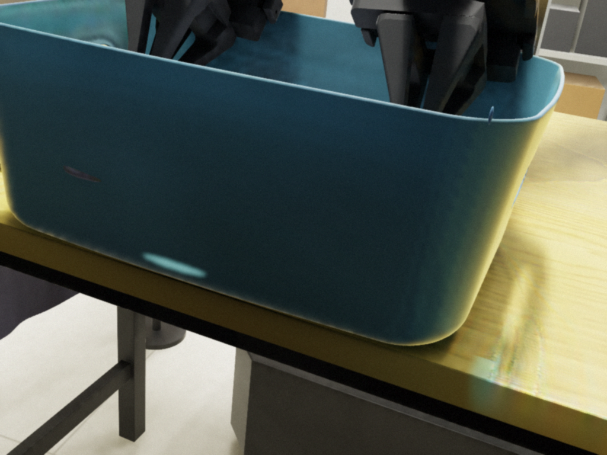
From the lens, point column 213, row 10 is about 415 mm away.
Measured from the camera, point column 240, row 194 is 307 mm away.
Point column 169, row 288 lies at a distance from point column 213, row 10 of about 177 mm.
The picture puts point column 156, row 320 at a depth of 1562 mm.
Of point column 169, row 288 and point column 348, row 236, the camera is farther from point column 169, row 288.
